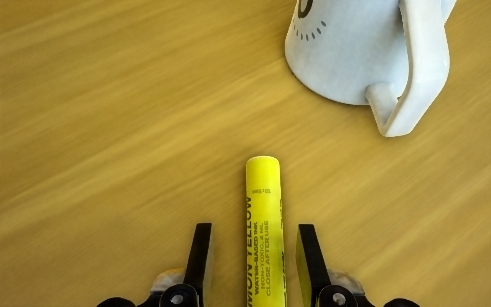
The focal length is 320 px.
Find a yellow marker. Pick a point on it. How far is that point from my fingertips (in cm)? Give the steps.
Where the fingertips would meet: pixel (254, 238), depth ≈ 15.2 cm
Yellow marker: pixel (264, 258), depth ≈ 14.5 cm
Ahead = object depth − fingertip depth = 14.5 − 15.2 = -0.7 cm
Right of the fingertips ≈ 0.4 cm
Down from the fingertips ≈ 0.7 cm
Straight-line distance = √(ahead² + right² + down²) = √((-0.7)² + 0.4² + 0.7²) = 1.1 cm
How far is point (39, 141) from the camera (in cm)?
19.6
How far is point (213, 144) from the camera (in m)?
0.194
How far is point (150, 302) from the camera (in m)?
0.109
